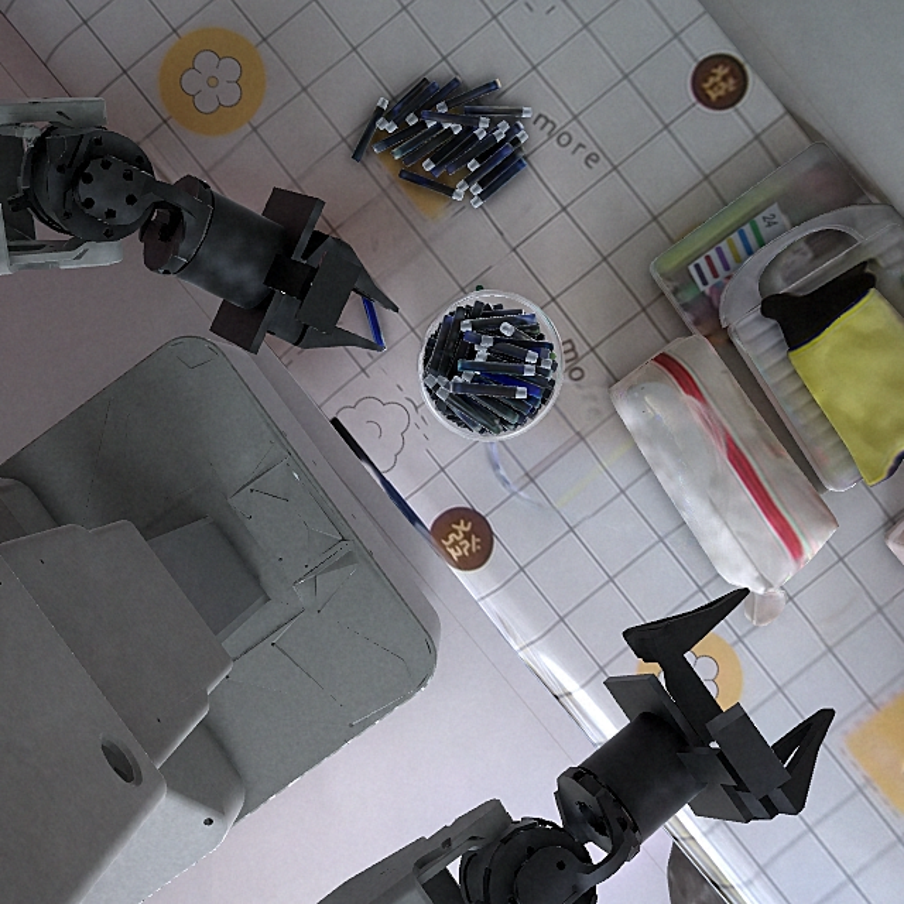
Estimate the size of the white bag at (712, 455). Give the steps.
Real span ≈ 18.1 cm
Endpoints: (647, 361), (795, 573)
Span in the image = √((795 − 647)² + (573 − 361)²) = 259 px
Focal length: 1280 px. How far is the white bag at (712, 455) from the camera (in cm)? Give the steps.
Depth = focal length × real span ÷ span in the image = 1280 × 18.1 ÷ 259 = 89.5 cm
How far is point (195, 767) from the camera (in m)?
1.382
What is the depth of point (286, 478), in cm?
147.6
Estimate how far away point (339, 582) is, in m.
1.477
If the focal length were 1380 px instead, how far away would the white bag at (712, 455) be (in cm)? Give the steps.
Depth = focal length × real span ÷ span in the image = 1380 × 18.1 ÷ 259 = 96.4 cm
